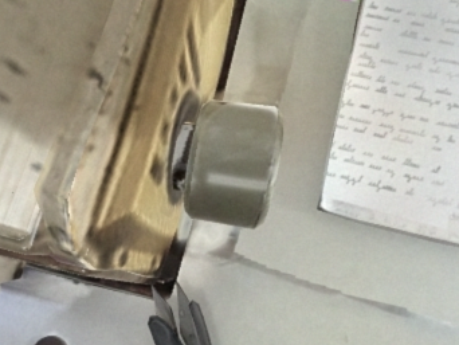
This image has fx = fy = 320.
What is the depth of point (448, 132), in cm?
20.2
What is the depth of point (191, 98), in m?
0.179
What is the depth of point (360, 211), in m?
0.196
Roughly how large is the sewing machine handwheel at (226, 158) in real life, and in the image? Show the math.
Real size ~ 5.9 cm
Edges: (215, 222), (236, 102)
Apparent size = sqrt((236 - 215)**2 + (222 - 102)**2) = 122 px
